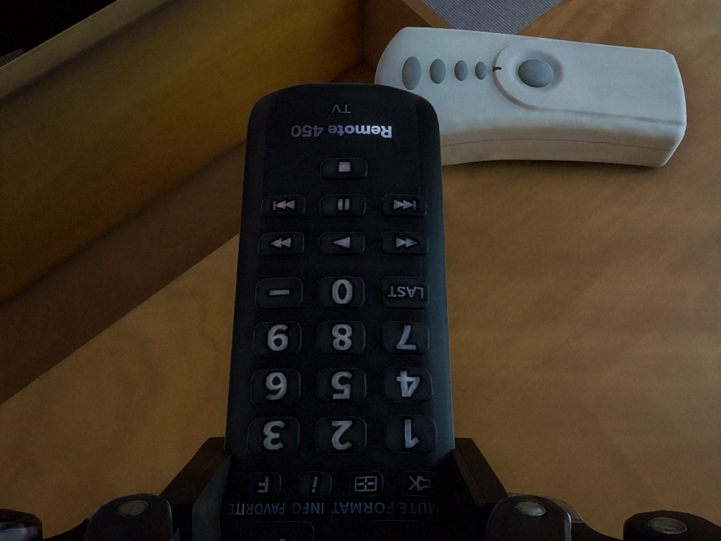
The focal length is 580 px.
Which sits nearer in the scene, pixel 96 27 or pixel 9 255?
pixel 96 27

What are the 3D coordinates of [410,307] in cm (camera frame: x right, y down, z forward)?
(1.1, 0.8, 13.2)

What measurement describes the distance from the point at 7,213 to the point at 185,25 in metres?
0.179

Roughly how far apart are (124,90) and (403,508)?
361 millimetres

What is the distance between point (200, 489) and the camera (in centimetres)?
10.4

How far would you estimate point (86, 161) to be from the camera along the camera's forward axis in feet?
1.358

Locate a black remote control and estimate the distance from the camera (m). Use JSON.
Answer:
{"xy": [363, 208], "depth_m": 0.139}

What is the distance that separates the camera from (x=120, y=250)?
1.595ft

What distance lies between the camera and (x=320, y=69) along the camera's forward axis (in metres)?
0.522

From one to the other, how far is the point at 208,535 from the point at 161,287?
0.390 meters

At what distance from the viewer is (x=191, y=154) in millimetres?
489

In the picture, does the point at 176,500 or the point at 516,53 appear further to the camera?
the point at 516,53

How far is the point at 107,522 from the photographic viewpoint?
86 mm

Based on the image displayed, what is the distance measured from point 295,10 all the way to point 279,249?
36.5 centimetres

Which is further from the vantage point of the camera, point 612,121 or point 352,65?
point 352,65

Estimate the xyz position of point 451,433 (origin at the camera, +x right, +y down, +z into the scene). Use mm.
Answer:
(20, 36, 126)

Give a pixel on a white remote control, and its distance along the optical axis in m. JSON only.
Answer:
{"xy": [574, 106], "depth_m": 0.235}

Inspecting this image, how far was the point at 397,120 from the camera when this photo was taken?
0.490ft

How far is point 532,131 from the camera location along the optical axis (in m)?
0.240
